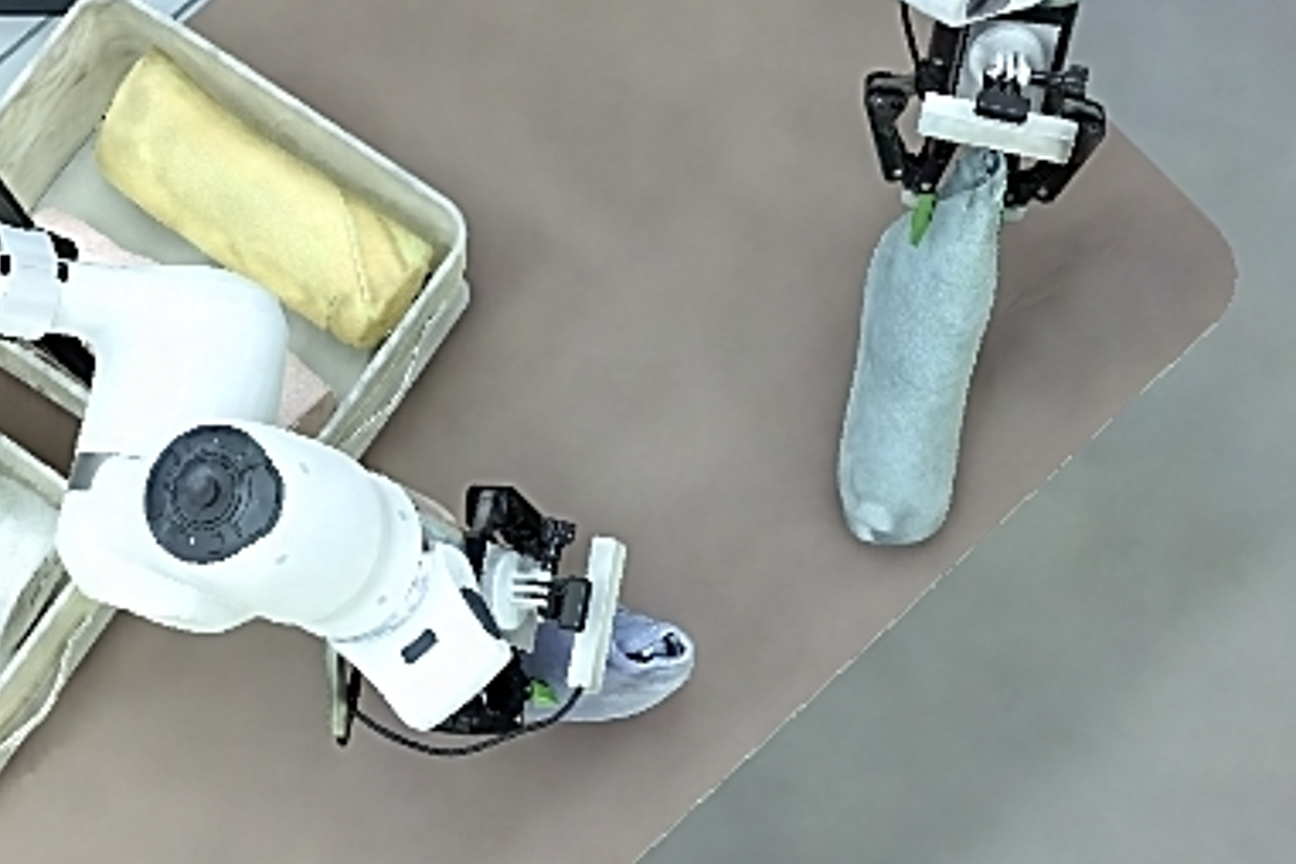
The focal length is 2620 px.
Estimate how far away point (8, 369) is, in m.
1.68
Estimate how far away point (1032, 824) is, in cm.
249.2
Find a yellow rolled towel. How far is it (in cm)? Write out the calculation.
Position in the image: (147, 147)
Edge pixels: (218, 260), (293, 156)
Size in the image = sqrt((293 - 218)^2 + (260 - 156)^2) = 128 px
Physical size: about 7.9 cm
Depth = focal length * physical size / size in the image = 2620 * 7.9 / 128 = 161.7 cm
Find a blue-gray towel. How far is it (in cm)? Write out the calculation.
Position in the image: (903, 301)
Edge pixels: (861, 331), (976, 354)
Size in the image = sqrt((976 - 861)^2 + (354 - 331)^2) = 117 px
Physical size: about 7.4 cm
Depth = focal length * physical size / size in the image = 2620 * 7.4 / 117 = 165.7 cm
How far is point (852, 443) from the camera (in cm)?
162.1
